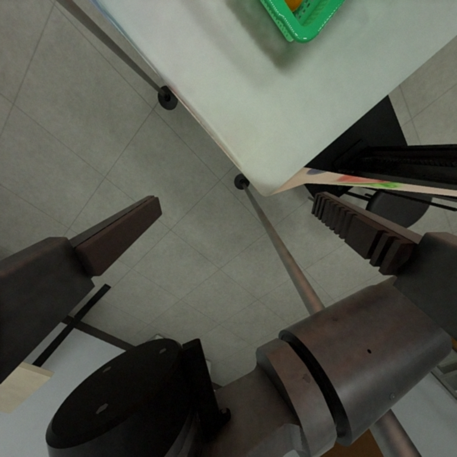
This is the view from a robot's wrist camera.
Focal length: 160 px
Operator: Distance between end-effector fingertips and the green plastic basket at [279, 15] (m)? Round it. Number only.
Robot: 0.40
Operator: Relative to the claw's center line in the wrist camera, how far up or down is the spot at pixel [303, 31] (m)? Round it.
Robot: up by 0.21
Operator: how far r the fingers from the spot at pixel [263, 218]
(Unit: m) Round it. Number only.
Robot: 0.43
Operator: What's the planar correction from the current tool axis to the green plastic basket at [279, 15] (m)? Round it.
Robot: right by 0.08, up by 0.23
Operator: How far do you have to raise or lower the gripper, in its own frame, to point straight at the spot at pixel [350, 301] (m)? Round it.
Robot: down by 0.09
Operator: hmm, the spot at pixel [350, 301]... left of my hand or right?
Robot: right
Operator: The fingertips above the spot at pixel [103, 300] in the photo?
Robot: yes
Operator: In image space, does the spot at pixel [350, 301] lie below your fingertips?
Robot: yes
